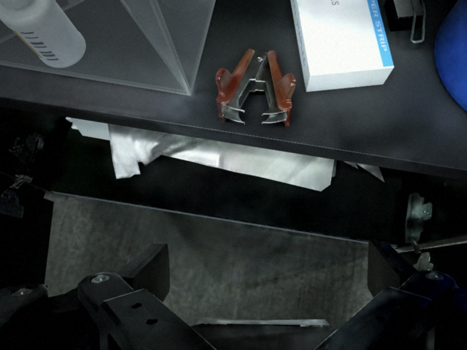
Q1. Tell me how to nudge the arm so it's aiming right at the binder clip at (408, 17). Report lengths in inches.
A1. Right 3.7in, then up 5.2in.

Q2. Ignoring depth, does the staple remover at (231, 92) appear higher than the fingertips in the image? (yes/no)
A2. Yes.

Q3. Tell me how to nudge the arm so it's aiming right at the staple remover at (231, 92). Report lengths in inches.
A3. Left 0.9in, then up 3.1in.

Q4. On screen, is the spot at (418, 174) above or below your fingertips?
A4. Above.

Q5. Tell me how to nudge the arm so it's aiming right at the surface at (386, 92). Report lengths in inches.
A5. Right 3.1in, then up 3.2in.

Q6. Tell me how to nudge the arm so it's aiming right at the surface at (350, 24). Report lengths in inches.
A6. Right 2.1in, then up 4.9in.

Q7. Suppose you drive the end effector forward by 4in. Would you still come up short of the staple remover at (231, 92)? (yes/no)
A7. No.

